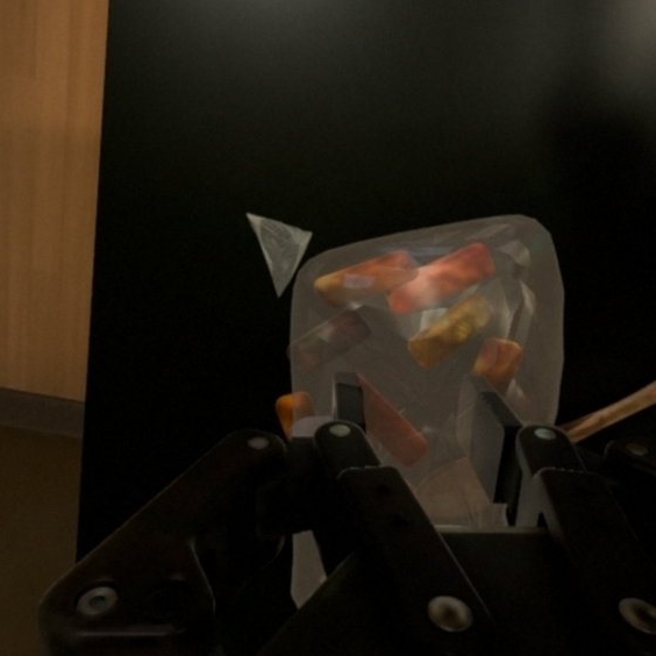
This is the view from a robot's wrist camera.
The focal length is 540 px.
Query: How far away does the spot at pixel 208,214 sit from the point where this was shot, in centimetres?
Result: Close to 33.0 cm.
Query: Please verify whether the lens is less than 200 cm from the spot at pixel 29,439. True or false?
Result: True
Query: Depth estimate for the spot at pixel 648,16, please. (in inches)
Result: I'd say 11.6 in.
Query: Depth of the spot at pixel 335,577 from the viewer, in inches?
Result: The camera is 3.4 in from the spot at pixel 335,577.
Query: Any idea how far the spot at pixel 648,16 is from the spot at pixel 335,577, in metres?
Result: About 0.343 m apart.
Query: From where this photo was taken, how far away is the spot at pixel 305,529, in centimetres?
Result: 12.2 cm or so.
